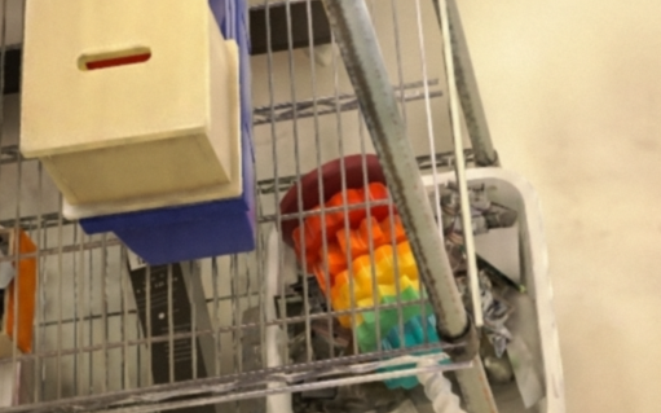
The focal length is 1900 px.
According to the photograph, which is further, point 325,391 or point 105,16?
point 325,391

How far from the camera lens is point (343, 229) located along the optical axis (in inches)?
81.14

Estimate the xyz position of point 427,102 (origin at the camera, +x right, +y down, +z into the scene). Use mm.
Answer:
(87, -93, 1704)

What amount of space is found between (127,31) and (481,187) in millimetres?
756

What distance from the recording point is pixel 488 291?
208.0 cm

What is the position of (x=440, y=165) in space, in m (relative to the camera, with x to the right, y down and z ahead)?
(0.138, -0.052, 2.380)

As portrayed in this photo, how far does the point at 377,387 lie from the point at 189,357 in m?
0.221

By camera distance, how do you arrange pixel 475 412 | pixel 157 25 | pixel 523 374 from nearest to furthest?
pixel 157 25, pixel 475 412, pixel 523 374

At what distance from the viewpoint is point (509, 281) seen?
82.43 inches

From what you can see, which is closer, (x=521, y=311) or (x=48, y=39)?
(x=48, y=39)

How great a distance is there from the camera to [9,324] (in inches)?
82.50

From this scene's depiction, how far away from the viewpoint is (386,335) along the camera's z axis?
204.6cm

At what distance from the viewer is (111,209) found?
5.078 feet

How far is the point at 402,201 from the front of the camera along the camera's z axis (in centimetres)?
137.1

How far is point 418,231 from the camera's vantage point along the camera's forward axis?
1.412 metres

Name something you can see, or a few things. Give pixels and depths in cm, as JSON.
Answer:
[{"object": "wooden box", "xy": [161, 74], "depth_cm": 147.3}]

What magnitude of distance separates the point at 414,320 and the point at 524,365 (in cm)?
15.5

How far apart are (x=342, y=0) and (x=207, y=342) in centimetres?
113.5
